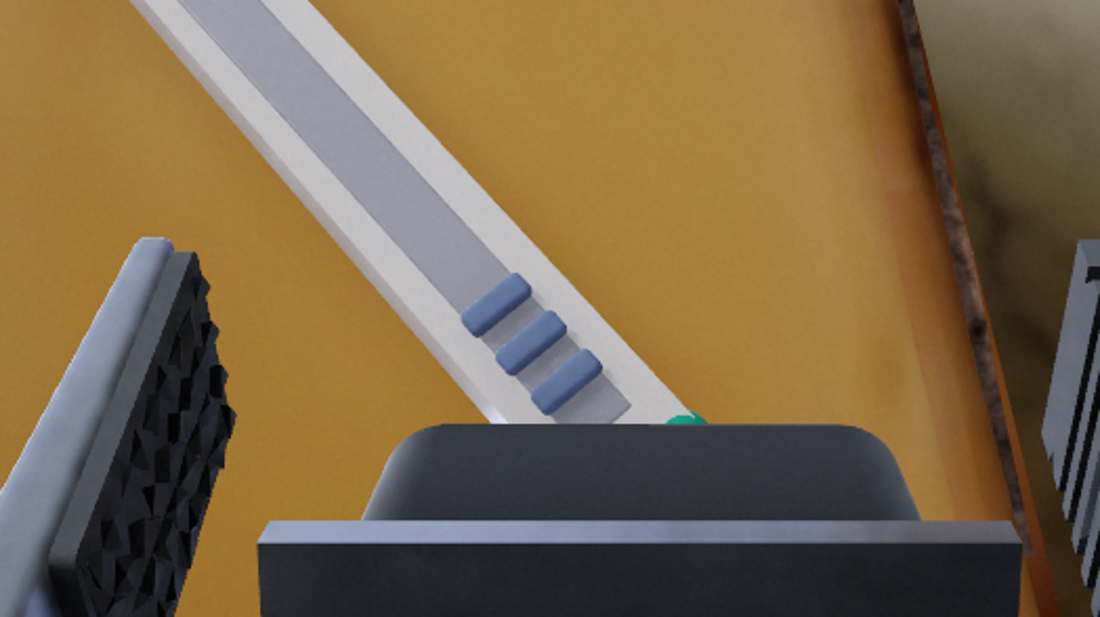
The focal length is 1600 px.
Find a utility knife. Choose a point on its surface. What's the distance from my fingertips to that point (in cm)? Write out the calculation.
Where the fingertips would meet: at (646, 340), depth ≈ 15.3 cm
Utility knife: at (351, 175), depth ≈ 21.7 cm
Forward = object depth - fingertip depth = 21.7 - 15.3 = 6.4 cm
Right of the fingertips ≈ -4.0 cm
Down from the fingertips ≈ -1.7 cm
Distance = √(forward² + right² + down²) = √(6.4² + (-4.0)² + (-1.7)²) = 7.7 cm
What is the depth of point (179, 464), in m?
0.14
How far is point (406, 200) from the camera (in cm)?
21.7
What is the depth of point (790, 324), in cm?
22.6
